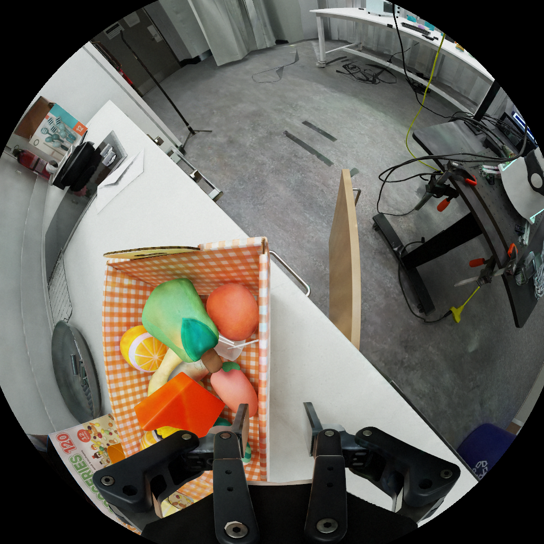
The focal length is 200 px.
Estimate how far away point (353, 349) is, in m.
0.196
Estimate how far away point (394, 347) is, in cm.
91.9
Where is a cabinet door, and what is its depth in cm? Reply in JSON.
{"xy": [345, 269], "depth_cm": 47.5}
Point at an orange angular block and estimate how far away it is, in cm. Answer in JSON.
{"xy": [180, 402], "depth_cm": 14.0}
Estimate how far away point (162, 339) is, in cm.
15.3
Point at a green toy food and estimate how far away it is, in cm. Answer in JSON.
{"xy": [178, 306], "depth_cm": 15.2}
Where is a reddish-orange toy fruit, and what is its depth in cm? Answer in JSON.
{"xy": [229, 299], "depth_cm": 17.1}
